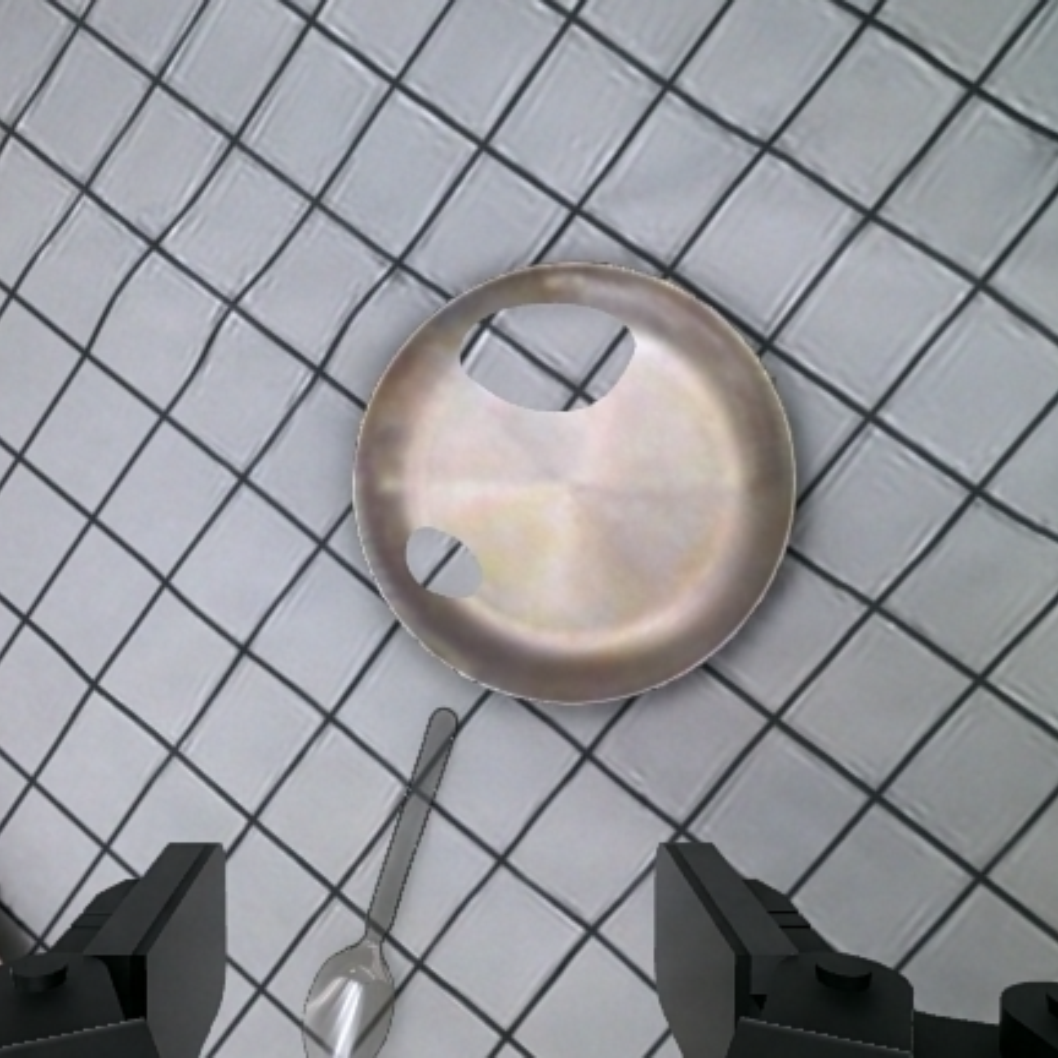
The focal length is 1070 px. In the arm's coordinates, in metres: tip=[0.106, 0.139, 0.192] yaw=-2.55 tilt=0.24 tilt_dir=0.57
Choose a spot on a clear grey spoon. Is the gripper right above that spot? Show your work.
Clear grey spoon: at (351, 995)
Going straight down, the gripper lands at: (592, 666)
Offset right in the image ≈ -0.082 m
Offset up in the image ≈ -0.118 m
Image right, in the arm's axes = (cos(yaw), sin(yaw)) = (cos(-2.55), sin(-2.55)) = (-0.830, -0.558)
Image up, in the arm's axes = (-sin(yaw), cos(yaw)) = (0.558, -0.830)
Move = offset right × image right + offset up × image up = -0.082 × (-0.830, -0.558) + (-0.118) × (0.558, -0.830) = (0.002, 0.144) m
Target = tip + move = (0.106, 0.139) + (0.002, 0.144) = (0.108, 0.283) m
Distance to move = √(0.002² + 0.144²) = 0.144 m
Lined up (within 0.02 m)? 0.144 ≥ 0.02, so no
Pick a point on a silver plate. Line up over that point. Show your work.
Silver plate: at (618, 513)
Going straight down, the gripper lands at: (592, 666)
Offset right in the image ≈ 0.008 m
Offset up in the image ≈ 0.050 m
Image right, in the arm's axes = (cos(yaw), sin(yaw)) = (cos(-2.55), sin(-2.55)) = (-0.830, -0.558)
Image up, in the arm's axes = (-sin(yaw), cos(yaw)) = (0.558, -0.830)
Move = offset right × image right + offset up × image up = 0.008 × (-0.830, -0.558) + 0.050 × (0.558, -0.830) = (0.021, -0.046) m
Target = tip + move = (0.106, 0.139) + (0.021, -0.046) = (0.127, 0.093) m
Distance to move = √(0.021² + (-0.046)²) = 0.051 m
Lined up before the move (within 0.02 m)? 0.051 ≥ 0.02, so no
